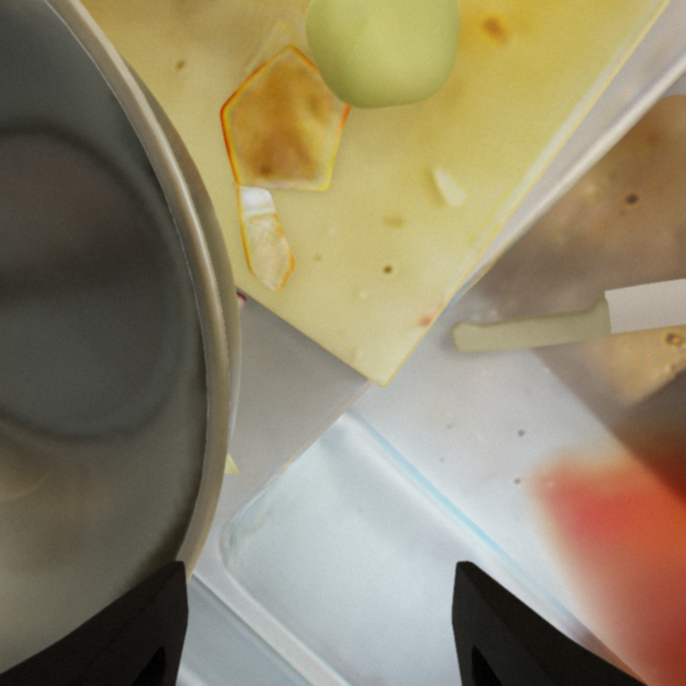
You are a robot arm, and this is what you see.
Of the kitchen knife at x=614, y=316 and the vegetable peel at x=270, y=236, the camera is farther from the kitchen knife.
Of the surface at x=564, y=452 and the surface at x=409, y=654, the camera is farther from the surface at x=564, y=452.
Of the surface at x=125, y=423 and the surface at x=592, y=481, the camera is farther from the surface at x=592, y=481.
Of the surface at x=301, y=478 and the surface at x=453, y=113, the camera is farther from the surface at x=301, y=478.
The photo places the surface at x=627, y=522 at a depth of 0.587 meters.
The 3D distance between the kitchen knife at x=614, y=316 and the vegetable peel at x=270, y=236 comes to 0.369 meters.
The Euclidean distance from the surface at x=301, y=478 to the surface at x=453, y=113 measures 0.370 meters.
